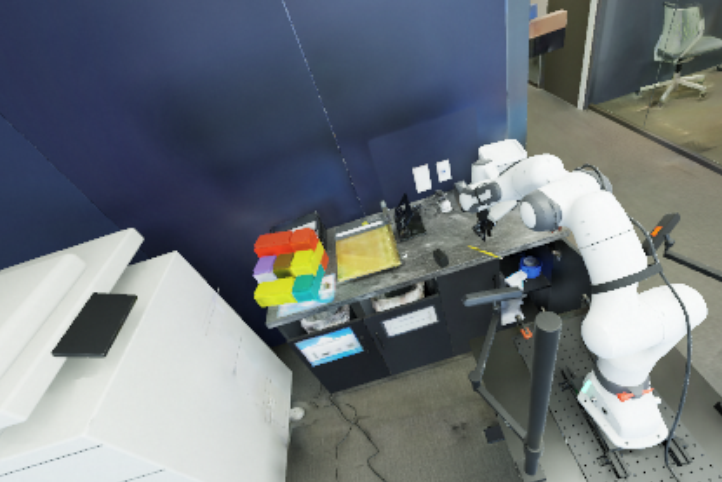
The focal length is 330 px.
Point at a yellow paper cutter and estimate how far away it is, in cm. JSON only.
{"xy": [371, 234], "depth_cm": 173.2}
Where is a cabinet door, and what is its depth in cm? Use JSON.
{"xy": [348, 347], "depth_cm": 177.5}
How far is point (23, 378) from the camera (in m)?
0.879
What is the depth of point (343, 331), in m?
1.681
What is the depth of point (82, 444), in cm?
94.1
